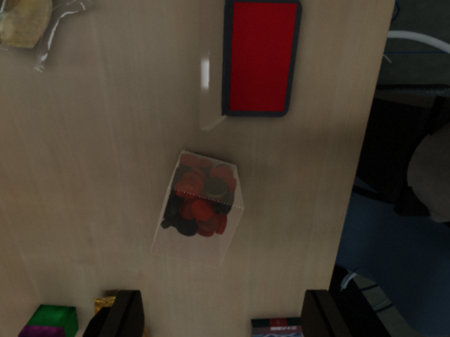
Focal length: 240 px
What gripper opening do I need for the clear box at 191,209? A rough figure will do.
About 8 centimetres.
How much does the clear box at 191,209 measure along its longest side? A rough figure will do.
I make the clear box at 191,209 about 13 centimetres.
distance camera the clear box at 191,209
A rough figure will do.
It's roughly 24 centimetres from the lens.
